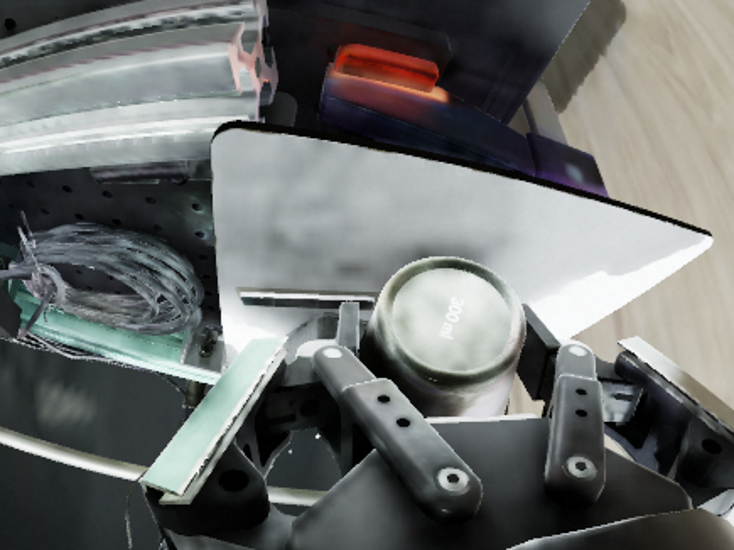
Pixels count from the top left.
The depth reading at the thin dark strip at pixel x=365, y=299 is 0.182 m.
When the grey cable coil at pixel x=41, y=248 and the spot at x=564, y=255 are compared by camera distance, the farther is the grey cable coil at pixel x=41, y=248.
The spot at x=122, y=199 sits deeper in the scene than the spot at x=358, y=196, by 0.074 m.
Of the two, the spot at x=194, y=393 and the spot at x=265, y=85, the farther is the spot at x=194, y=393.
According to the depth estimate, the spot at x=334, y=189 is 0.124 m from the camera.
